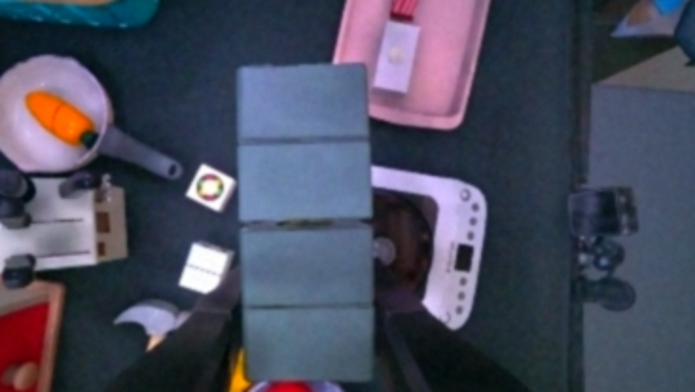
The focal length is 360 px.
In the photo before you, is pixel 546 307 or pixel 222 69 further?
pixel 546 307

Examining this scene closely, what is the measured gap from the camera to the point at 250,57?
394mm

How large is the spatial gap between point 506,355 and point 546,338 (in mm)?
48

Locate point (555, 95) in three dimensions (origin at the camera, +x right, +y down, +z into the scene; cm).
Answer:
(22.5, -10.9, 44.4)

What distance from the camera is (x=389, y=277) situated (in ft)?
0.397

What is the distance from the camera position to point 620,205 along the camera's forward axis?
1.260ft

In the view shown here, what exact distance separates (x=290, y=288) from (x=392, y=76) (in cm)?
33.5

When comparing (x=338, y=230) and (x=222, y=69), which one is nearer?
(x=338, y=230)

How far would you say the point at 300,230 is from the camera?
0.097 metres

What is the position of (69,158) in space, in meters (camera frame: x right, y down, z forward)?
(-0.301, -0.041, 0.350)

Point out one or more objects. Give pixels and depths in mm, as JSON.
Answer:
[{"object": "grey-green block", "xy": [288, 260], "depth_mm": 96}]

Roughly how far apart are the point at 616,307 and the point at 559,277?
0.053m

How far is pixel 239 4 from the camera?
1.300 feet

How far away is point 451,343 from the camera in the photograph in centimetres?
9.3

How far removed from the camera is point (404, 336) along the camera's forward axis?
0.309ft

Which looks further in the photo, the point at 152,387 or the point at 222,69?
the point at 222,69

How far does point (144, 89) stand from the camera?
0.373 metres

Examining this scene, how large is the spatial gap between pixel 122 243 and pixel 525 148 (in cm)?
44.8
